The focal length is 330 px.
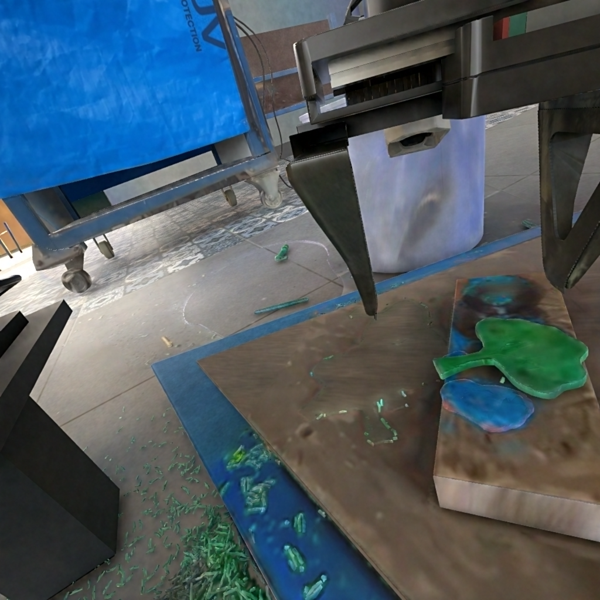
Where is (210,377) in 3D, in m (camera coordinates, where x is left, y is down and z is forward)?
(0.069, 0.060, 0.255)

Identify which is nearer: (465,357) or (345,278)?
(465,357)

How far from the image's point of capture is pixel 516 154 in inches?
26.43

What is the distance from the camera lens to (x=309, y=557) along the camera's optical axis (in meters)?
0.134

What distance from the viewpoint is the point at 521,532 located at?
11.3 cm

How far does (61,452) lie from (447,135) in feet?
1.318

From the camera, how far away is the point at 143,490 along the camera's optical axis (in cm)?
24.2

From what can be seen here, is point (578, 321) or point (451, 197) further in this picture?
point (451, 197)

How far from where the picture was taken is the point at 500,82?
0.082 metres

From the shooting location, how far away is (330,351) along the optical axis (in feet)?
0.770

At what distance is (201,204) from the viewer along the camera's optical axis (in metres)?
1.765

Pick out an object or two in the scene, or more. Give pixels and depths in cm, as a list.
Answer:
- wooden block [490,442]: 12.1 cm

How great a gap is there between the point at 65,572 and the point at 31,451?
7.9 cm

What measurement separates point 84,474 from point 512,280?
0.298 metres

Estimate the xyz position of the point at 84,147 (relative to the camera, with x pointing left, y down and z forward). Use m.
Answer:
(0.475, -0.336, 0.725)

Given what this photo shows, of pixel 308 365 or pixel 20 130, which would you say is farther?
pixel 20 130

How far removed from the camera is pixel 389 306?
259 millimetres

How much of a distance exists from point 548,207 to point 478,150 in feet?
0.838
